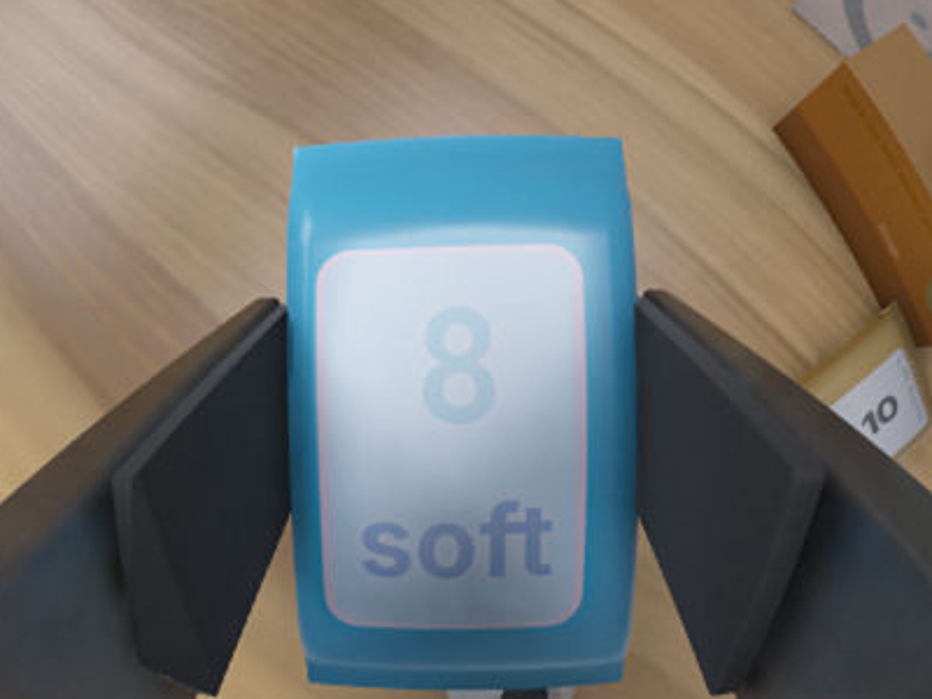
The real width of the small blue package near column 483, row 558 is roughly 5.0 centimeters.
